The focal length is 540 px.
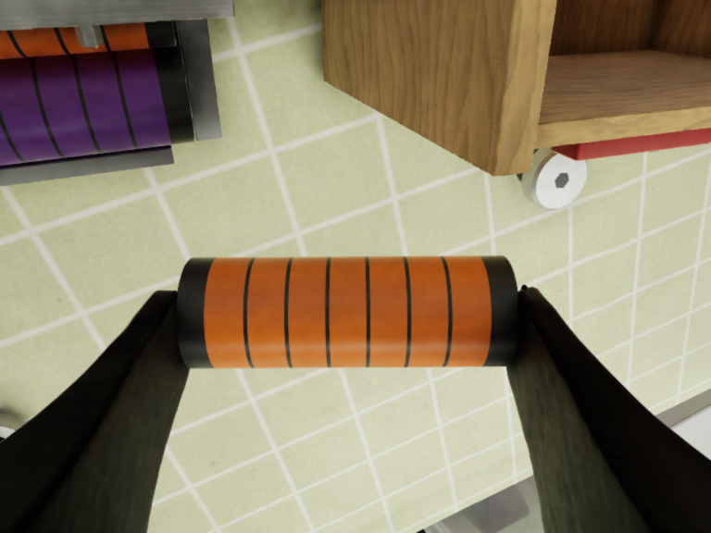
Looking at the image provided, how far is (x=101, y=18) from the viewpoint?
0.12 m

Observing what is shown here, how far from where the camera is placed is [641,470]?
86 mm

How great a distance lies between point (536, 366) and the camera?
0.397 ft

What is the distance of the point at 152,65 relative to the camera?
14.7 cm

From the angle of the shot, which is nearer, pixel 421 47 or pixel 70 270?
pixel 421 47

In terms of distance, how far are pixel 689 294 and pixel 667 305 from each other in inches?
0.70

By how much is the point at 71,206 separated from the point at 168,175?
3.7cm

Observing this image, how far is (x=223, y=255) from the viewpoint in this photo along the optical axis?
9.07 inches

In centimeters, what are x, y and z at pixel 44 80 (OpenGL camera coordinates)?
(-8.1, 4.8, -14.0)

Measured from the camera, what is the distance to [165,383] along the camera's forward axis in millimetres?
128

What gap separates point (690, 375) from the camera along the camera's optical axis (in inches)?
15.67

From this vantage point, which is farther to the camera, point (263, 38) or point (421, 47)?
point (263, 38)

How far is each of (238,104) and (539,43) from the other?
0.435 ft

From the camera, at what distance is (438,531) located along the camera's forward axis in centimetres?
47.3

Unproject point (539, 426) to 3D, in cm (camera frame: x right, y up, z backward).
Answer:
(4.1, -3.6, -12.1)

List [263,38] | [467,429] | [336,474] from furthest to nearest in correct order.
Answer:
[467,429] > [336,474] > [263,38]

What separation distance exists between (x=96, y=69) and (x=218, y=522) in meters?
0.25
